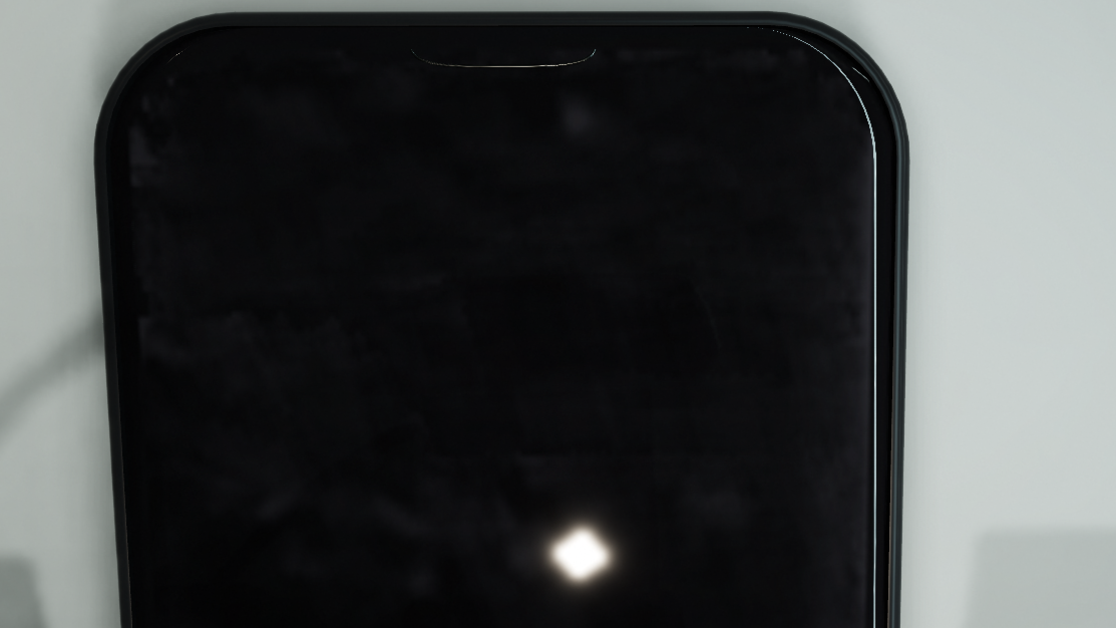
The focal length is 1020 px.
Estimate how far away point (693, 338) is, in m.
0.103
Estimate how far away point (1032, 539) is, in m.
0.119
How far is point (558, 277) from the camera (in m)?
0.102
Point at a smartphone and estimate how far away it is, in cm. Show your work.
Pixel: (470, 626)
Edge pixels: (115, 542), (902, 542)
Size in pixels = 902 − 115 = 787 px
True size ≈ 8.1 cm
Depth = focal length × true size ÷ size in pixels = 1020 × 8.1 ÷ 787 = 10.5 cm
